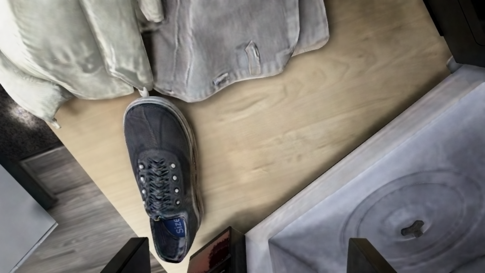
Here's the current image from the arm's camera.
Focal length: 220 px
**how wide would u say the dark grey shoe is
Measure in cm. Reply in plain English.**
The width of the dark grey shoe is 8.2 cm.

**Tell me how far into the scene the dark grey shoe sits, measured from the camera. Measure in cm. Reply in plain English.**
From the viewpoint of this photo, the dark grey shoe is 26.8 cm away.

